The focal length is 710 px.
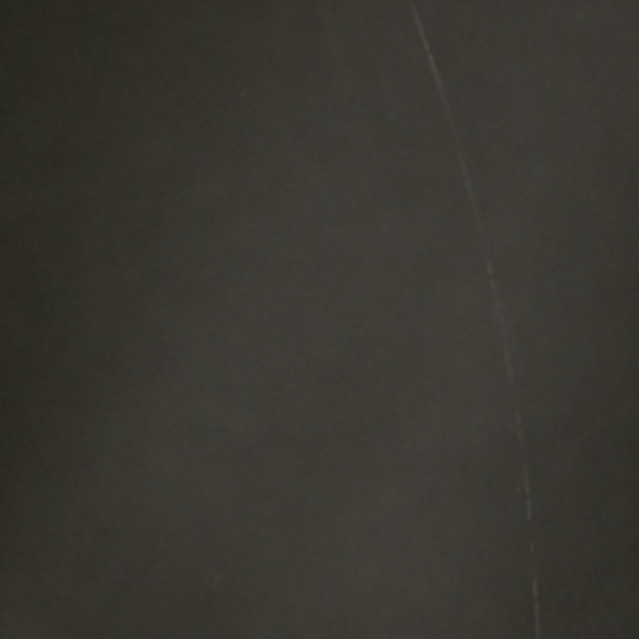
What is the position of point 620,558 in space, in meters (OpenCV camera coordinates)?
(0.093, 0.067, 0.191)

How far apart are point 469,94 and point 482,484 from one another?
10.4 centimetres

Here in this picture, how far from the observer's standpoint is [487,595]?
0.180m

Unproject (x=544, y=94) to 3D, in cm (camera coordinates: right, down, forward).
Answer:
(6.6, -6.5, 19.3)

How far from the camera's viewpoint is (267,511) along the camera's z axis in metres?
0.167

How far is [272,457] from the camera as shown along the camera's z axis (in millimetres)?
168

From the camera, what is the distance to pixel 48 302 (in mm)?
157

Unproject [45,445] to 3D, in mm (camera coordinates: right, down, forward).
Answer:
(-64, 29, 155)

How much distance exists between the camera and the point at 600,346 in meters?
0.192

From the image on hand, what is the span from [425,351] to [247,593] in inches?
2.96

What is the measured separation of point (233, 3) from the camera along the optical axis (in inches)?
6.80

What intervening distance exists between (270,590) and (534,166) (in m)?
0.134

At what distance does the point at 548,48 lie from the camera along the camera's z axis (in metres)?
0.195

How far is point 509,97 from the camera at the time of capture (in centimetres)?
19.0

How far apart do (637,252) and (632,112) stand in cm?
4.4

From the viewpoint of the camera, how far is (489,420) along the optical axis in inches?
7.17
